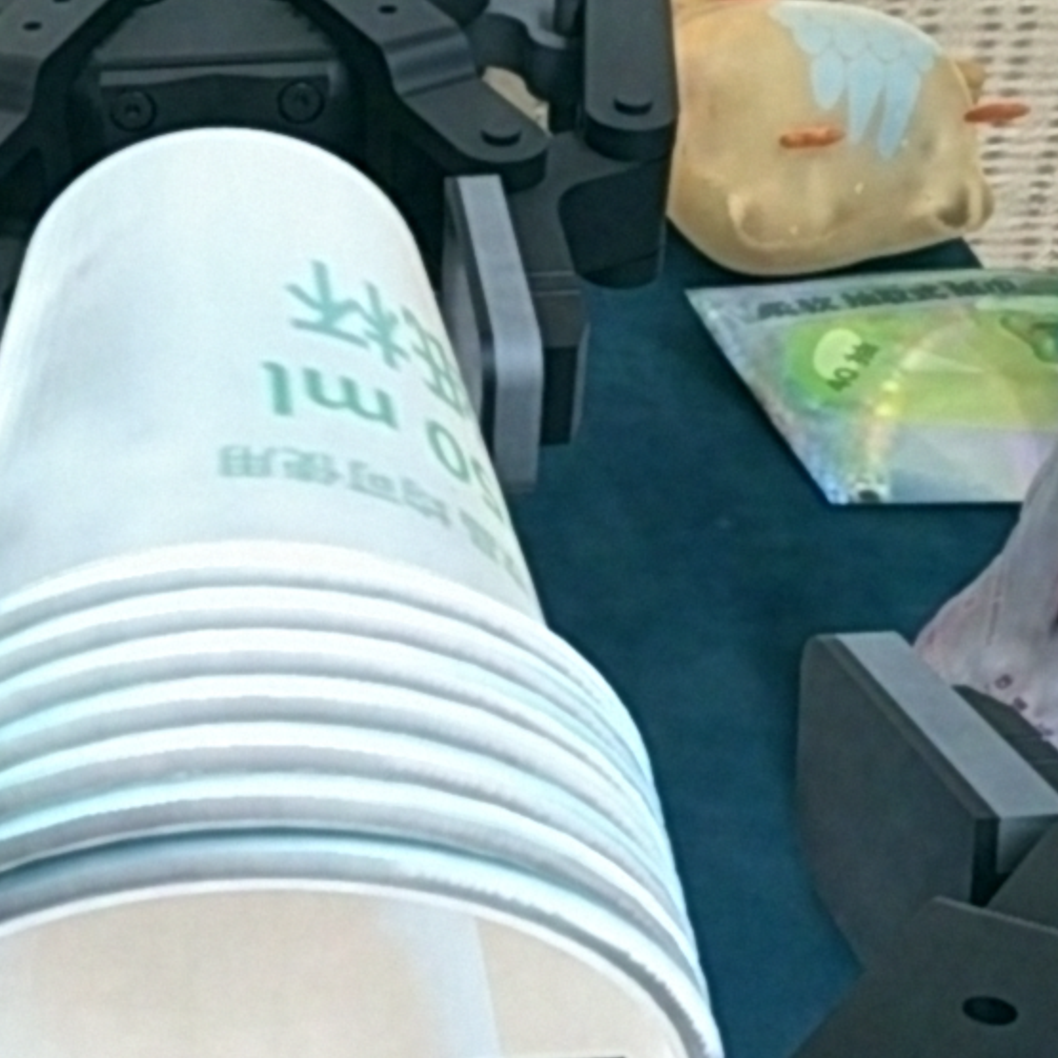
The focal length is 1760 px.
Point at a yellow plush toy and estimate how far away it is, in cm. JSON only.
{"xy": [820, 124], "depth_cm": 63.8}
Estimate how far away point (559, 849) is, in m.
0.120
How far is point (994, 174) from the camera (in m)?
1.190
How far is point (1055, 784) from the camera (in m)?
0.126
